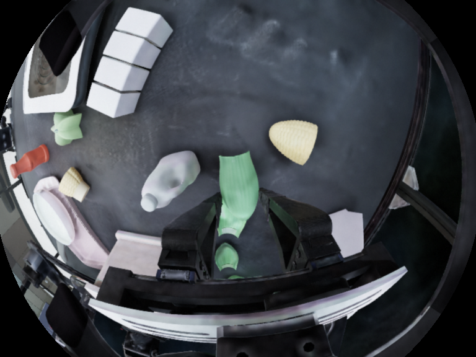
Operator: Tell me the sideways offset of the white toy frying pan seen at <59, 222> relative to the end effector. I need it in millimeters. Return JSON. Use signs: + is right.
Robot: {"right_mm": -360}
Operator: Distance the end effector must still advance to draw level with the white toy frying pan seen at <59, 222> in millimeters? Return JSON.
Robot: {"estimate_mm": 12}
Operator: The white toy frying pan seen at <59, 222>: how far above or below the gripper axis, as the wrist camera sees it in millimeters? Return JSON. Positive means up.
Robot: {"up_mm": -84}
